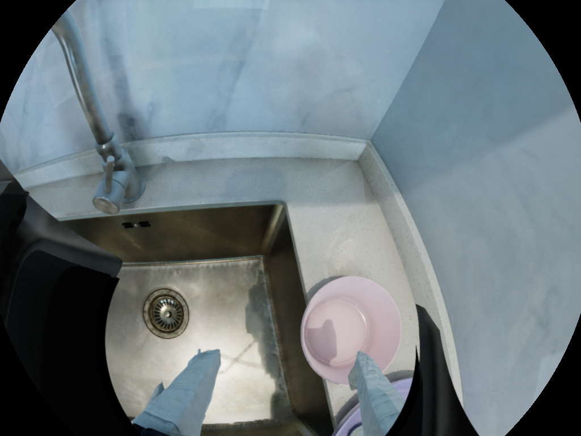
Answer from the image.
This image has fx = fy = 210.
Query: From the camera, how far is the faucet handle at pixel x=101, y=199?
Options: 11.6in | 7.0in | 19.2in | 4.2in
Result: 7.0in
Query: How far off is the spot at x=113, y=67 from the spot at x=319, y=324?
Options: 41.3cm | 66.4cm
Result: 41.3cm
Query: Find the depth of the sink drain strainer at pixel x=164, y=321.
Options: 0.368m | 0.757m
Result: 0.368m
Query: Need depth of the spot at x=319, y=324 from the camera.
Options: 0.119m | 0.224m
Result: 0.224m
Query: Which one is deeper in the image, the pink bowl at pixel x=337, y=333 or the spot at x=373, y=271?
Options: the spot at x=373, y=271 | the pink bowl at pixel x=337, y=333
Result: the spot at x=373, y=271
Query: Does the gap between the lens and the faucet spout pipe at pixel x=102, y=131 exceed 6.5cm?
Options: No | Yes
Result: Yes
